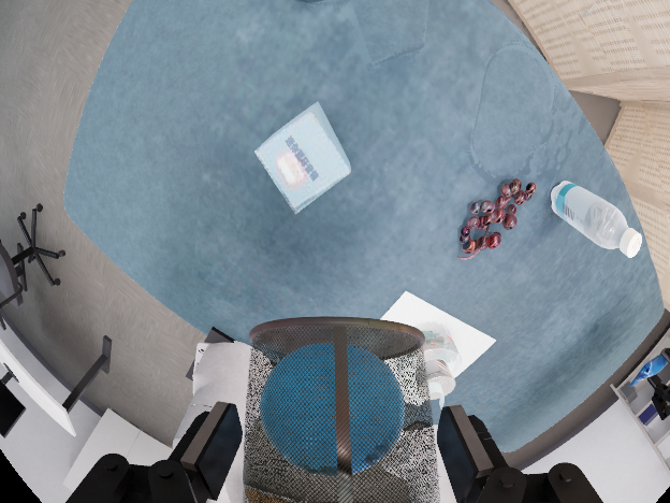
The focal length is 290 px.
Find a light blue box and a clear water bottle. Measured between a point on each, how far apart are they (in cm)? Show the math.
Light blue box: pixel (310, 141), depth ≈ 26.8 cm
Clear water bottle: pixel (592, 212), depth ≈ 26.5 cm
Difference in the image plane ≈ 34.3 cm
Depth difference = 26.8 - 26.5 = 0.3 cm
Distance = √(difference in the image plane² + depth difference²) = √(34.3² + 0.3²) = 34.3 cm
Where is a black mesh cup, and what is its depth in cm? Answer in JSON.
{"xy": [345, 333], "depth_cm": 9.5}
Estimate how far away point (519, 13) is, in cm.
81.9
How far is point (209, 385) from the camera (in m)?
0.371
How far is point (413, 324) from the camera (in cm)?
43.9
